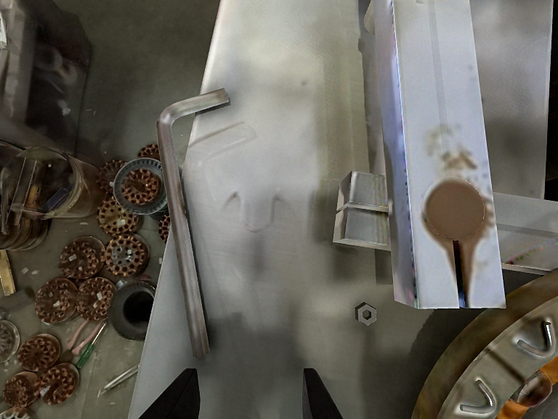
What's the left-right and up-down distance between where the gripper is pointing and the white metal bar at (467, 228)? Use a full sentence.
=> The alignment correction needed for the white metal bar at (467, 228) in the end effector's frame is 7.0 centimeters to the right and 3.7 centimeters up.
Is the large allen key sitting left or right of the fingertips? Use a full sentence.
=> Relative to my fingers, the large allen key is on my left.
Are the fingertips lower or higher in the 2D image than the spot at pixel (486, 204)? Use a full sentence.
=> The fingertips are lower in the 2D image.
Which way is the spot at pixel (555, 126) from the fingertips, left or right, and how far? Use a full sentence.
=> The side offset from the fingertips to the spot at pixel (555, 126) works out to 15.6 centimeters to the right.
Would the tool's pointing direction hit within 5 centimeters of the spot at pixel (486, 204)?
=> nope
